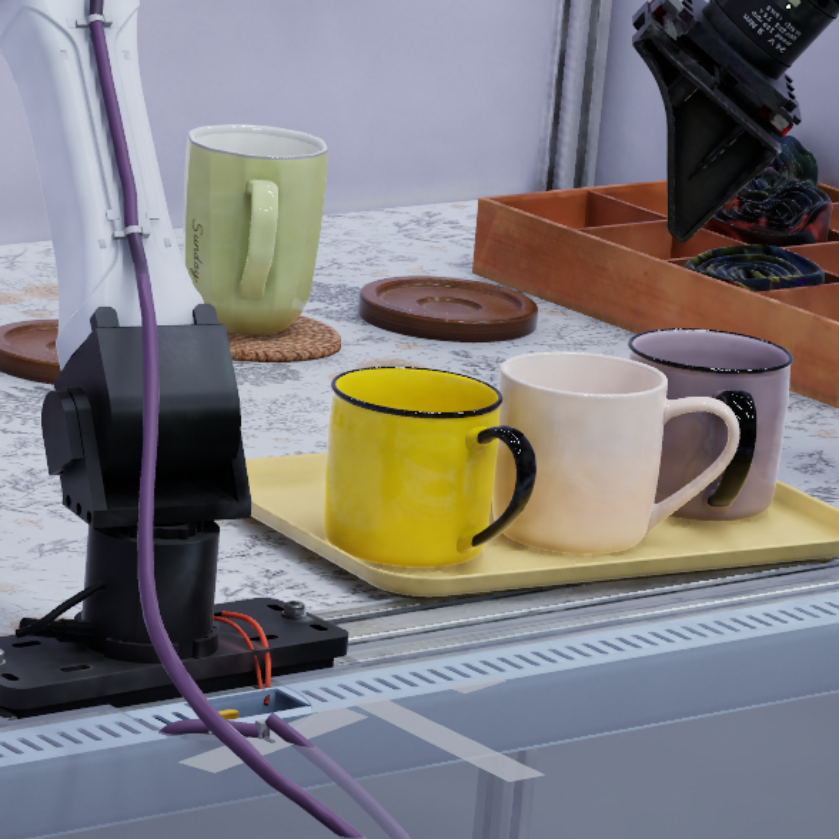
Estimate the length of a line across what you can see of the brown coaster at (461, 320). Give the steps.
Actual size ≈ 11.0 cm
Edges: (358, 300), (537, 318)
Apparent size = √((537 - 358)² + (318 - 300)²) = 180 px
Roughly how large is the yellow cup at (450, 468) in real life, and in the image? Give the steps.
Actual size ≈ 11.3 cm
Edges: (325, 463), (536, 472)
Apparent size = √((536 - 325)² + (472 - 463)²) = 211 px
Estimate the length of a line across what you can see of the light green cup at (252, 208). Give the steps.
Actual size ≈ 13.2 cm
Edges: (245, 333), (258, 125)
Apparent size = √((258 - 245)² + (333 - 125)²) = 208 px
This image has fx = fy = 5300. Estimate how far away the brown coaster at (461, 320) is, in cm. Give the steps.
Distance = focal length × actual size / apparent size = 5300 × 11.0 / 180 = 323.9 cm
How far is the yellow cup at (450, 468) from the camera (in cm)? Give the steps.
Distance = focal length × actual size / apparent size = 5300 × 11.3 / 211 = 283.8 cm
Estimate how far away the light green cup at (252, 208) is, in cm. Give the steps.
Distance = focal length × actual size / apparent size = 5300 × 13.2 / 208 = 336.3 cm
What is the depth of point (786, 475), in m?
2.98
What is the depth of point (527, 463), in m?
2.70
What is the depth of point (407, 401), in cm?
278.2
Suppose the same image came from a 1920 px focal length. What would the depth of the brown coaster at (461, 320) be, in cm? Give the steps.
Distance = focal length × actual size / apparent size = 1920 × 11.0 / 180 = 117.3 cm
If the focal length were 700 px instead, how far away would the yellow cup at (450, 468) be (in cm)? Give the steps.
Distance = focal length × actual size / apparent size = 700 × 11.3 / 211 = 37.5 cm
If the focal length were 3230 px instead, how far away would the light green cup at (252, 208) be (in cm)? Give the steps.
Distance = focal length × actual size / apparent size = 3230 × 13.2 / 208 = 205.0 cm
